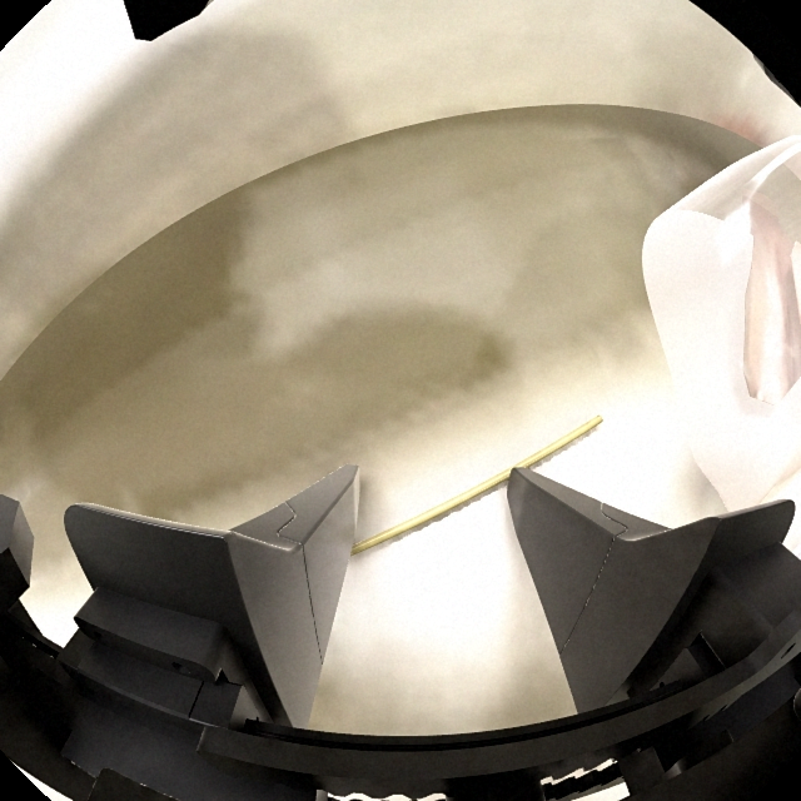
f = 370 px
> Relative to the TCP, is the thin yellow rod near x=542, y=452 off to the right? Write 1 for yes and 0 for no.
1
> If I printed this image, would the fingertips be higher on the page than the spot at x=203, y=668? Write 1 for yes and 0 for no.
1
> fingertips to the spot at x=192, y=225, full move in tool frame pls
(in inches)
left: 4.0, up: 3.6, forward: 1.9
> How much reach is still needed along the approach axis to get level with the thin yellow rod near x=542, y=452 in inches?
0.2
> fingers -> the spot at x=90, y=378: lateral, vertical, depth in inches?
left: 5.5, up: 1.2, forward: 0.7
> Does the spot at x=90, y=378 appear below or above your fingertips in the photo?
above
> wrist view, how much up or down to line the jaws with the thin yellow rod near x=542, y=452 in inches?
up: 0.3
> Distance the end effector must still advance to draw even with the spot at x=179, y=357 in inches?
0.8
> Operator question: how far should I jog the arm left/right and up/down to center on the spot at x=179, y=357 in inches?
left: 3.6, up: 1.5
